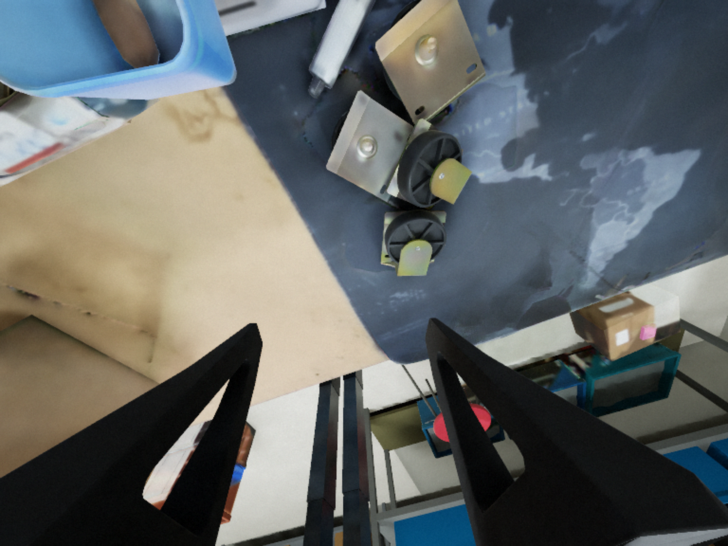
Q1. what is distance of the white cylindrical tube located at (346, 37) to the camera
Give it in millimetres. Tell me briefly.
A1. 145 millimeters from the camera.

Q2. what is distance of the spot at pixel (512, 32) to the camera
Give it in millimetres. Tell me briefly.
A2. 162 millimeters from the camera.

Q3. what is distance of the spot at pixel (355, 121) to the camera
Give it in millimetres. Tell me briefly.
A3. 159 millimeters from the camera.

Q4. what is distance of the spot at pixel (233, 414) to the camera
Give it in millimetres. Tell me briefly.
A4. 86 millimeters from the camera.

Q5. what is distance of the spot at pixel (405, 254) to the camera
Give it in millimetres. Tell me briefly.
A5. 199 millimeters from the camera.

